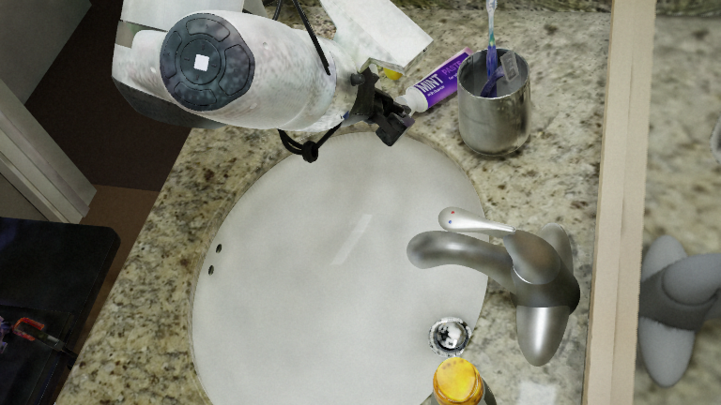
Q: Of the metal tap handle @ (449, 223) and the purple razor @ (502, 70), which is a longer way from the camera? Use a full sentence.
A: From the camera's viewpoint, the farther of the metal tap handle @ (449, 223) and the purple razor @ (502, 70) is the purple razor.
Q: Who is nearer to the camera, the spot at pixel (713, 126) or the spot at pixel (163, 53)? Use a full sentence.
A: Between the spot at pixel (713, 126) and the spot at pixel (163, 53), the one that comes first in depth is the spot at pixel (713, 126).
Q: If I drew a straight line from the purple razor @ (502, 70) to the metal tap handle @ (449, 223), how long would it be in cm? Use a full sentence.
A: The actual distance between the purple razor @ (502, 70) and the metal tap handle @ (449, 223) is close to 21.7 cm.
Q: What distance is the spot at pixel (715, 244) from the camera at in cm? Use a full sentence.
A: In camera coordinates, the spot at pixel (715, 244) has a depth of 21.6 cm.
